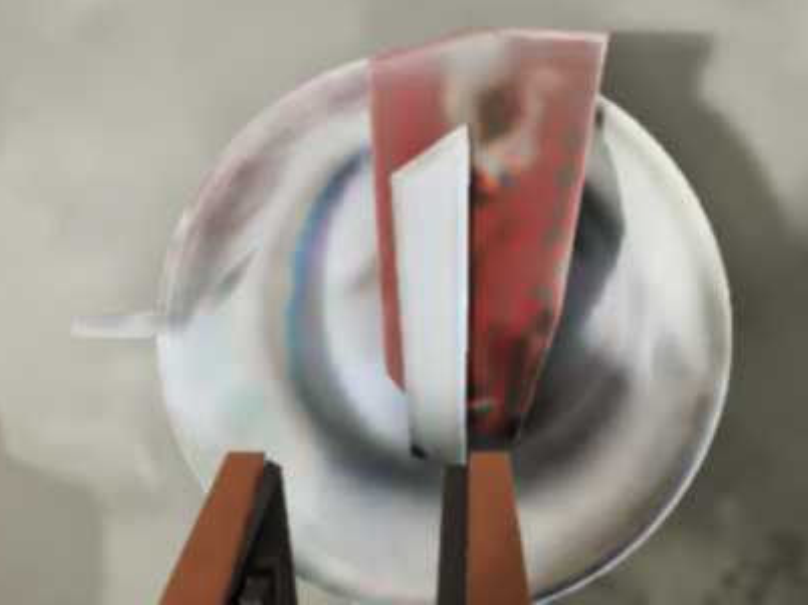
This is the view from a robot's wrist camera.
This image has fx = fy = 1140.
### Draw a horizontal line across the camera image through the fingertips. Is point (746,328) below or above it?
Above.

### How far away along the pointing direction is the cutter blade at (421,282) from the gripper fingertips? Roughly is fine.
6 centimetres.

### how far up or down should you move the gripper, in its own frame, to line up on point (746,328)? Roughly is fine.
2 centimetres down.

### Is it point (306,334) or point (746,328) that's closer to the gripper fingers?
Point (306,334).

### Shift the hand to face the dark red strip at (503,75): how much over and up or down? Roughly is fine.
2 centimetres right, then 4 centimetres up.

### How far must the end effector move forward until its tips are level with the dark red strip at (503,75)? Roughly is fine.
5 centimetres.

